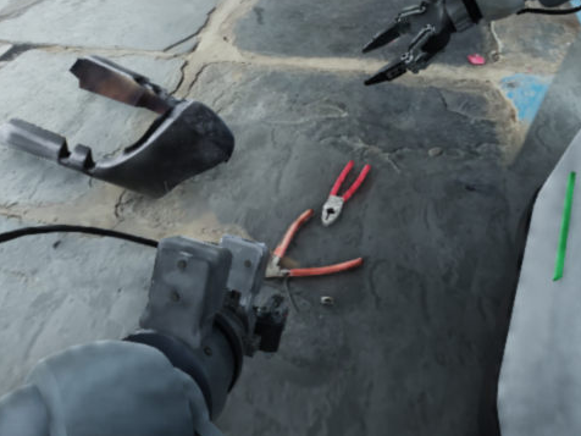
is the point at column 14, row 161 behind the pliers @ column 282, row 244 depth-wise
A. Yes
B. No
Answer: A
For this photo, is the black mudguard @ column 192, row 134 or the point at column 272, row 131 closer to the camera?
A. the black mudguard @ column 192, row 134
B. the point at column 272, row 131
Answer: A
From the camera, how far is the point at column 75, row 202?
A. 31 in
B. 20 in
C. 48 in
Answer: A
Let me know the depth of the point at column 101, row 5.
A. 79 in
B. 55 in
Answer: B
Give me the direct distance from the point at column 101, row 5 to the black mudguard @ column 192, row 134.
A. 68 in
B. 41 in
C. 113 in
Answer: B
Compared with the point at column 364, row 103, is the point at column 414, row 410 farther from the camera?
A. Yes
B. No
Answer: B
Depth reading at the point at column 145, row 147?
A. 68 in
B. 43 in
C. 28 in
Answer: C
